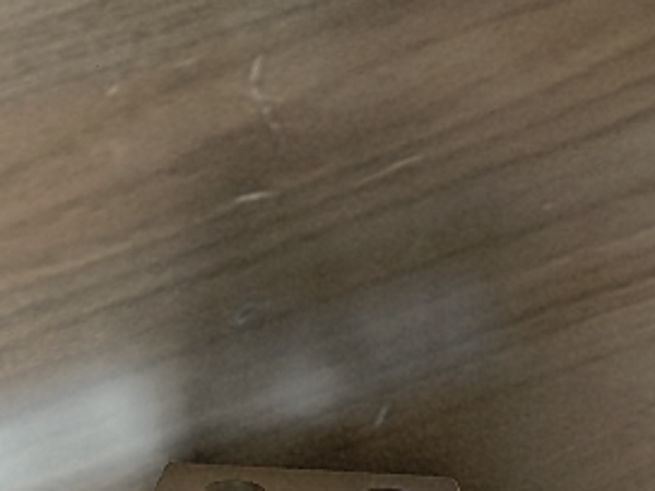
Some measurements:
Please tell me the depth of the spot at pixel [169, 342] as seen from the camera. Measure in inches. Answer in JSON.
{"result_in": 6.4}
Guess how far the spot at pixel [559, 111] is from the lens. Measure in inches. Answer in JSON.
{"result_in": 6.5}
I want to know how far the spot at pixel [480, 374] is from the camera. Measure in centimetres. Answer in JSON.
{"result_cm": 16.6}
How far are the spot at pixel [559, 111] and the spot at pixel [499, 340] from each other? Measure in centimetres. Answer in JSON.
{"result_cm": 4.9}
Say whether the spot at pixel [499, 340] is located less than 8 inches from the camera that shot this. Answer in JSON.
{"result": true}
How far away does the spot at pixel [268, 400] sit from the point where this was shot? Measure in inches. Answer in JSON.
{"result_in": 6.5}
